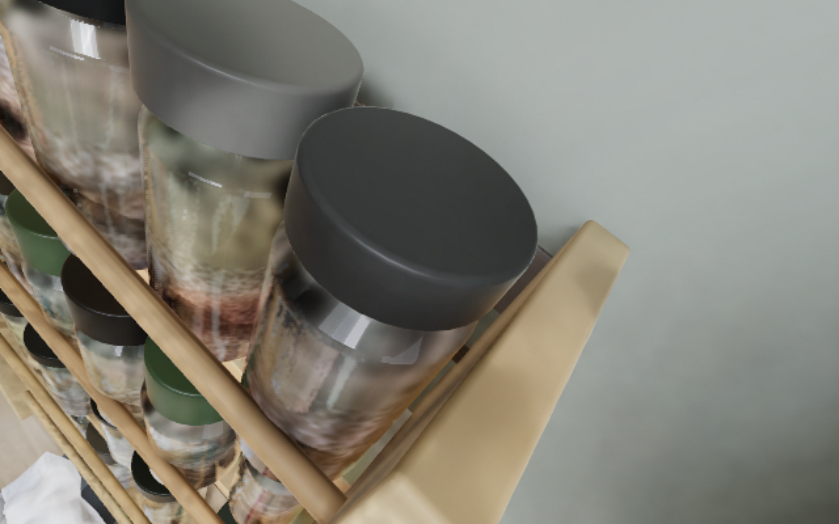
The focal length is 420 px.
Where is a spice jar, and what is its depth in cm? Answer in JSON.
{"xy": [386, 239], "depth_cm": 5.9}
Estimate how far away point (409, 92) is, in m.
0.14
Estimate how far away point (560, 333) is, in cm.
8.3
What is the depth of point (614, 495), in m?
0.16
